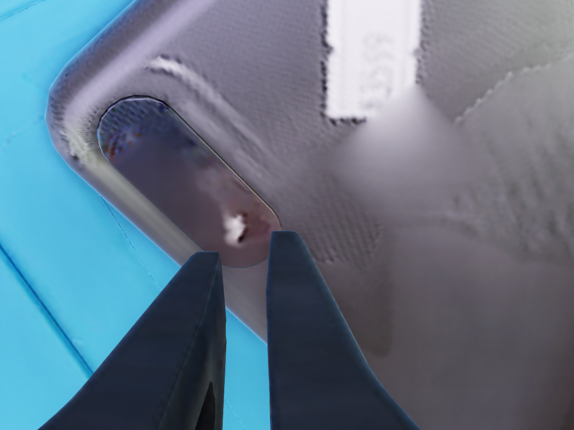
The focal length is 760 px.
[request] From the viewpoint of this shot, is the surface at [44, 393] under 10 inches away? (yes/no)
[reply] yes
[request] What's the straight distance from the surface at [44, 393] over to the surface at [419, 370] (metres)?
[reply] roughly 0.069 metres
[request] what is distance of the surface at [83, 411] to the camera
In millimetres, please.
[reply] roughly 55 millimetres
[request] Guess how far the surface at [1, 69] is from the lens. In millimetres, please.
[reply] roughly 114 millimetres
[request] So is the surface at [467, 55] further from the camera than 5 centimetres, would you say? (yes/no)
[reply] yes
